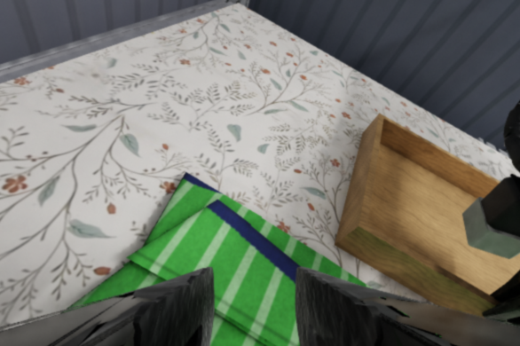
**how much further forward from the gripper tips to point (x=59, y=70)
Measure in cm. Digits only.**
22.2

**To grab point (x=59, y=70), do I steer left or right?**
left

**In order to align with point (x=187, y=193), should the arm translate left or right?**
left

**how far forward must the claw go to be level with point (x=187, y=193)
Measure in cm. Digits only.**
14.0

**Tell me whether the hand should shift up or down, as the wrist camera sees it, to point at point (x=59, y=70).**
up

